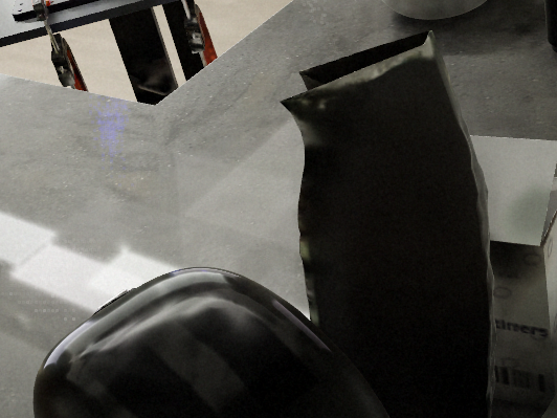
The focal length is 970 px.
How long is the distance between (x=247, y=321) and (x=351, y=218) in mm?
92

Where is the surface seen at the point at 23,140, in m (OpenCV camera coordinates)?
(-0.297, -0.079, 1.123)

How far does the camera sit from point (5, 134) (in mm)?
1146

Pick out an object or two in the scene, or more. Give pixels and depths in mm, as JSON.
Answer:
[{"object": "dark brown bag", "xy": [388, 277], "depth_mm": 558}]

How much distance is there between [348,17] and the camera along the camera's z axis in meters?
1.20

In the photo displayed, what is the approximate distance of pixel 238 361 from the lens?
1.562 ft

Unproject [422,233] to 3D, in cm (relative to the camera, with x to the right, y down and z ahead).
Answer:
(8.1, 1.3, 54.2)

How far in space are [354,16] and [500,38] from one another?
8.06 inches

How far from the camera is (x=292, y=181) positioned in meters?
0.93

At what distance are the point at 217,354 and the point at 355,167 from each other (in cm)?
13.4

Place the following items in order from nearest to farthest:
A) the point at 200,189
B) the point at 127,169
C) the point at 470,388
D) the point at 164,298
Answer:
the point at 164,298, the point at 470,388, the point at 200,189, the point at 127,169

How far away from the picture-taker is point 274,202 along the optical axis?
35.83 inches

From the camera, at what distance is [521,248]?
573mm

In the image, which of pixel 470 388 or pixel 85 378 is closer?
pixel 85 378

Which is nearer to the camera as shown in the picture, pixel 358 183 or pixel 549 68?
pixel 358 183

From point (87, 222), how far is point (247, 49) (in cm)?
35.0

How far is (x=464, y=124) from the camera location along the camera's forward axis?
21.34 inches

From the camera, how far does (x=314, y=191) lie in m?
0.55
